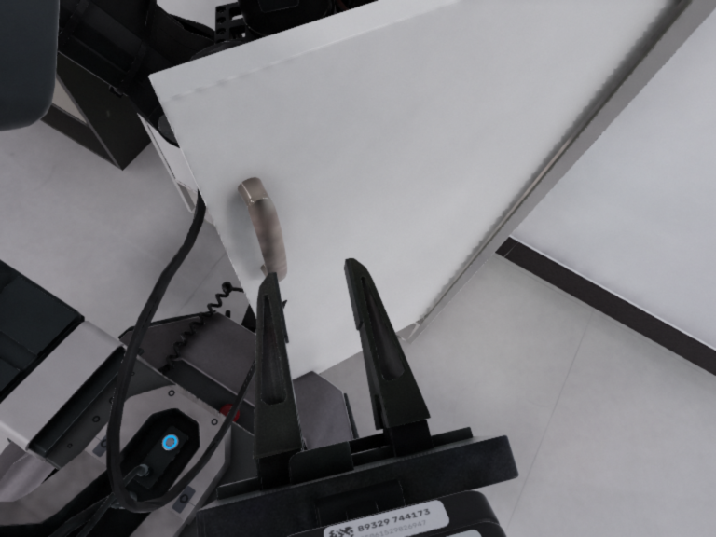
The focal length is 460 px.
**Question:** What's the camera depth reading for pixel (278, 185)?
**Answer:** It's 215mm away.

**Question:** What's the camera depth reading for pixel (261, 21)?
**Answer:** It's 270mm away.

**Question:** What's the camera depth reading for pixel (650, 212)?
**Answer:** It's 788mm away.

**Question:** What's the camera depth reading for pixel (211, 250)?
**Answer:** It's 1057mm away.

